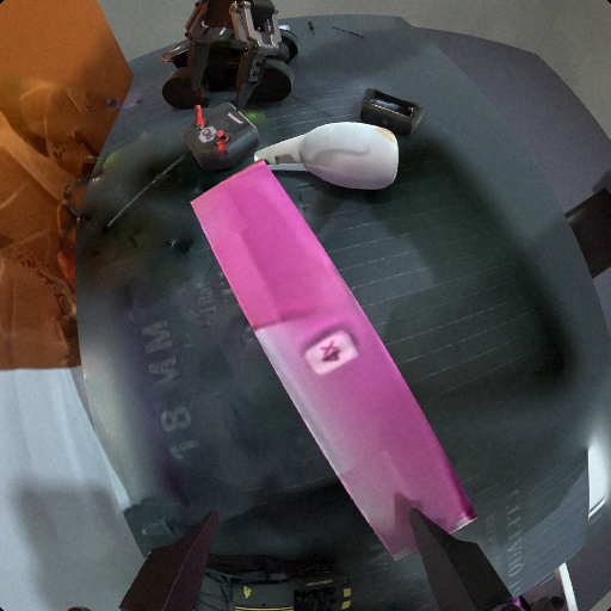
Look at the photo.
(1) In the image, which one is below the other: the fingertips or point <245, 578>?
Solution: Point <245, 578>
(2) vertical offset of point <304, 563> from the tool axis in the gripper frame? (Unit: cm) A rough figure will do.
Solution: 16 centimeters down
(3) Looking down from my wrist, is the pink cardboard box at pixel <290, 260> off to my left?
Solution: Yes
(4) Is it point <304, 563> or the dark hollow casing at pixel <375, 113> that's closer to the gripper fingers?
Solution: Point <304, 563>
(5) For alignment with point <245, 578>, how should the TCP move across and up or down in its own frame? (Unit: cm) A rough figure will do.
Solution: 5 centimeters to the left; 15 centimeters down
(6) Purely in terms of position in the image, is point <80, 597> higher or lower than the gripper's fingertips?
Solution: Lower
